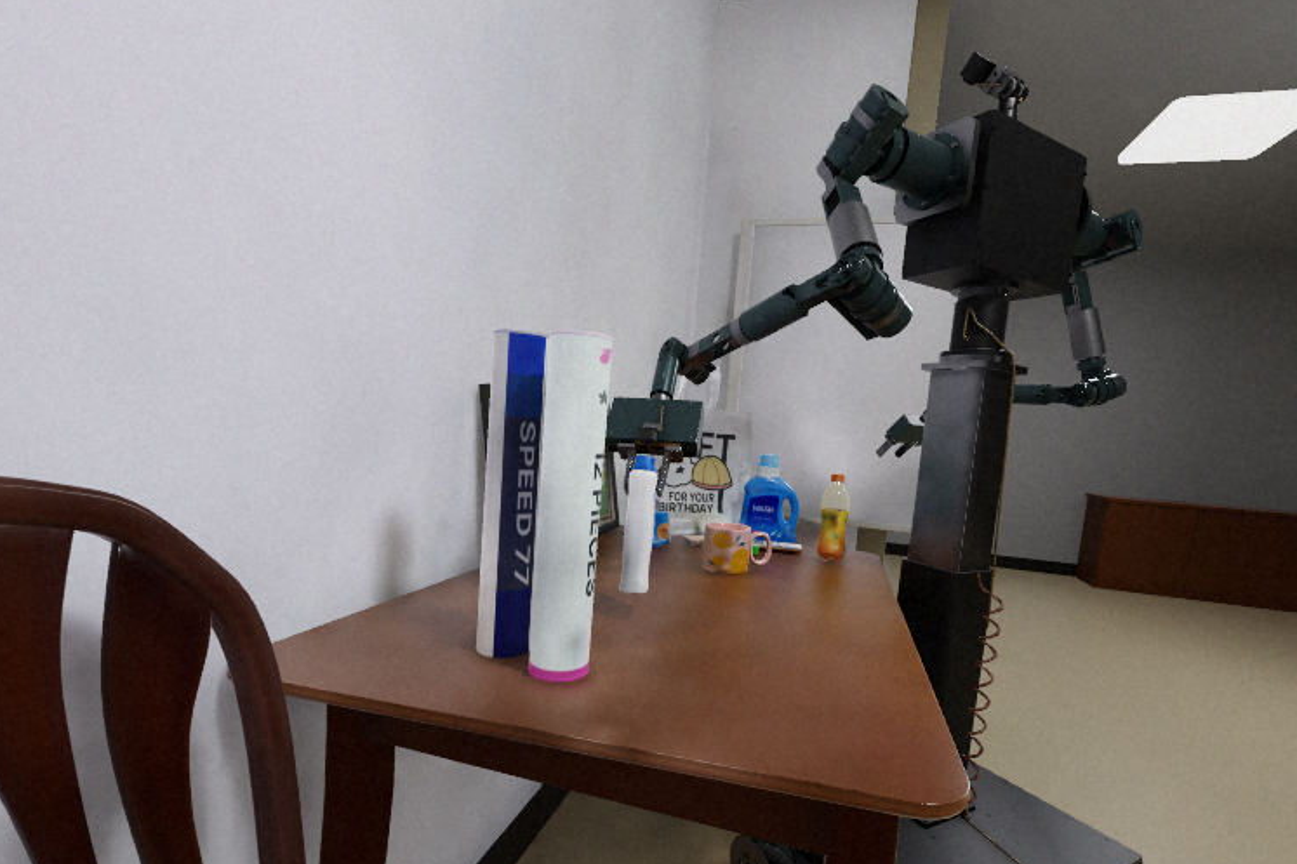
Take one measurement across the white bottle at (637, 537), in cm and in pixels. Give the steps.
Physical span ~ 20.7 cm
Edge pixels: (633, 594), (645, 455)
Span in the image = sqrt((645 - 633)**2 + (594 - 455)**2) = 140 px
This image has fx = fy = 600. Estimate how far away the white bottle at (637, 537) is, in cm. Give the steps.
Distance from the camera = focal length * physical span / span in the image = 600 * 20.7 / 140 = 88.7 cm
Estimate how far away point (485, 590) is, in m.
0.74
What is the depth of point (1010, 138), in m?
1.10
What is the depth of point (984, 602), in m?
1.27
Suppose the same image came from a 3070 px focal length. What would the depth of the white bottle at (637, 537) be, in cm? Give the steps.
Distance from the camera = focal length * physical span / span in the image = 3070 * 20.7 / 140 = 453.9 cm
